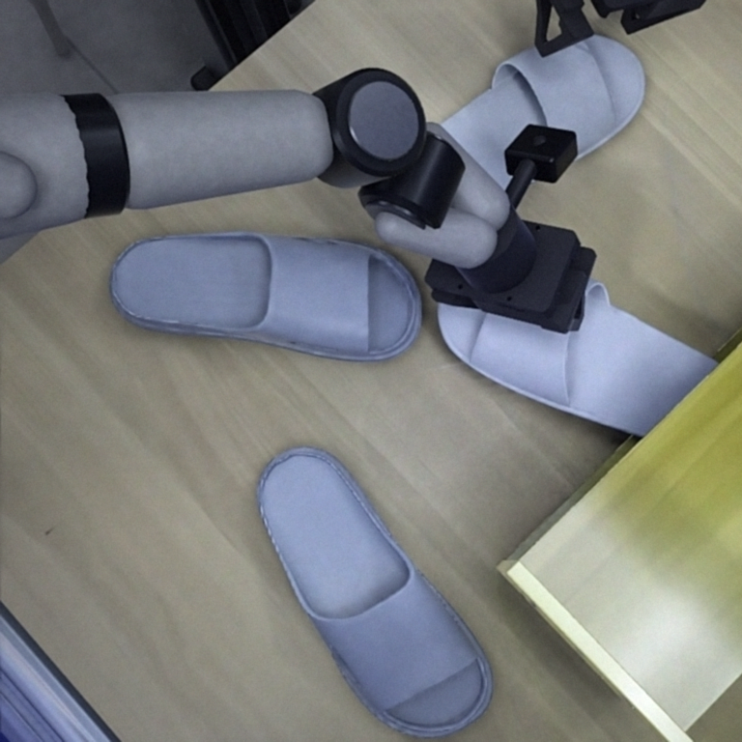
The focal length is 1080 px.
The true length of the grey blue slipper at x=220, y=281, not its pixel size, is 0.274 metres.
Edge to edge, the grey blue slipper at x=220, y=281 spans 0.097 metres.
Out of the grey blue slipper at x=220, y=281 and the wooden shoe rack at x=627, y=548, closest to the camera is the wooden shoe rack.
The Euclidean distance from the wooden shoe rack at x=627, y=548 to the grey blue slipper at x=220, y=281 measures 0.454 metres.
